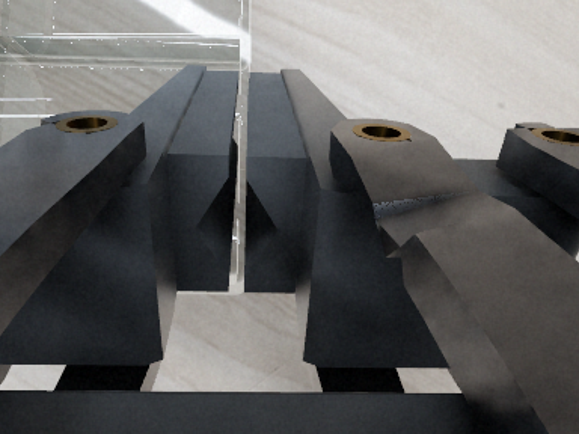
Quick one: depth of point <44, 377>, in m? 0.128 m.
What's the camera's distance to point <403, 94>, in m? 0.145 m.
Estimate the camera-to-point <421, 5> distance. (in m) 0.149 m.
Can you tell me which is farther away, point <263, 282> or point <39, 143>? Point <263, 282>.
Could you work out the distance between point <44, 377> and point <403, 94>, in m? 0.138 m.
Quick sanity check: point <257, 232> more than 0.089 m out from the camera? No.
